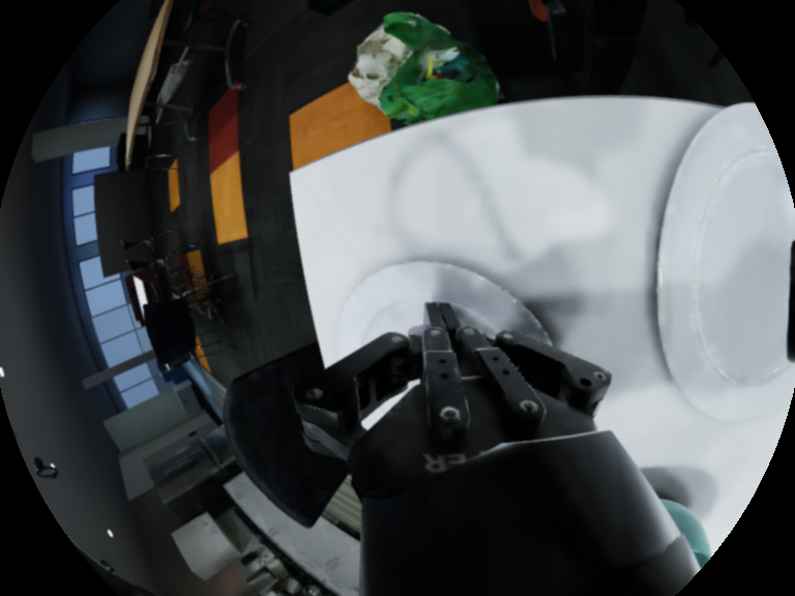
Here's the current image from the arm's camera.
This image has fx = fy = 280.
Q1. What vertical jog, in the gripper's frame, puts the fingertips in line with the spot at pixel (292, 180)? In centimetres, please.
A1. 9.1 centimetres up

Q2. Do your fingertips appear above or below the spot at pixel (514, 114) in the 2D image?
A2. Below

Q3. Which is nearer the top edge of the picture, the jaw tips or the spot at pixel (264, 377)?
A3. The jaw tips

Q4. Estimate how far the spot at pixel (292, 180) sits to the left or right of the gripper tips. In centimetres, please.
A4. 11.8 centimetres left

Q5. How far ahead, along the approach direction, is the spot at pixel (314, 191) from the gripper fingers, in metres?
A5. 0.081 metres

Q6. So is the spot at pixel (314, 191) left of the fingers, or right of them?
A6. Left

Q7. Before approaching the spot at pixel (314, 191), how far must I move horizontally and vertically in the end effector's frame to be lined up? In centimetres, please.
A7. 9.2 centimetres left / 7.8 centimetres up

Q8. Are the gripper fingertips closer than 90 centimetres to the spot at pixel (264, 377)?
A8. Yep

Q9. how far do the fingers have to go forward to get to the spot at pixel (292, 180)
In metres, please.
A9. 0.099 metres

